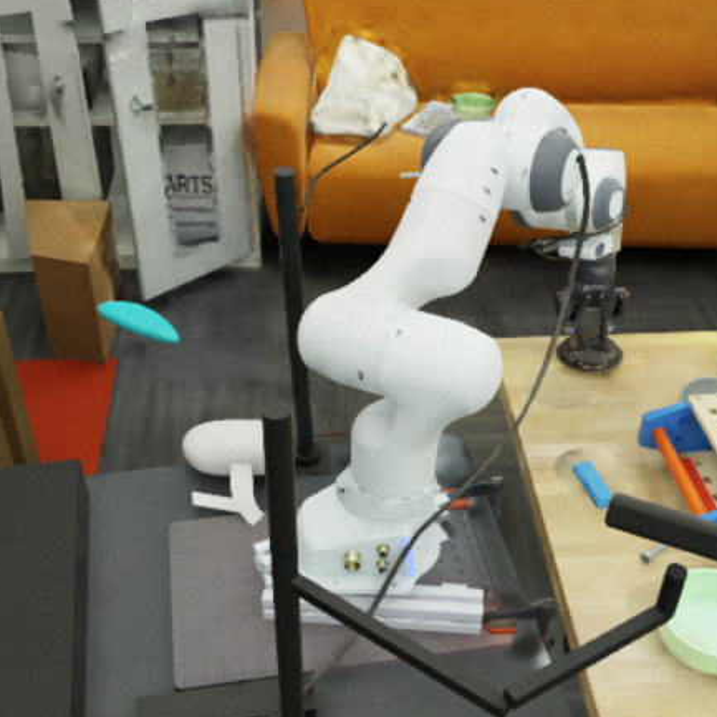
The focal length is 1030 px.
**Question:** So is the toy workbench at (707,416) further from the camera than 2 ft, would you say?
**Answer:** Yes

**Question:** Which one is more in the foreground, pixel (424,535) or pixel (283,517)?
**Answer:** Pixel (283,517)

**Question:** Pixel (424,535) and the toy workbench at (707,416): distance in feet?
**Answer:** ~1.8 ft

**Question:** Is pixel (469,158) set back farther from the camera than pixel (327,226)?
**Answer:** No

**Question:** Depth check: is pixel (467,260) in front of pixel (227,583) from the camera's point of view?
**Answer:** Yes

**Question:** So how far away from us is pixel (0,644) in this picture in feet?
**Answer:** ~4.2 ft

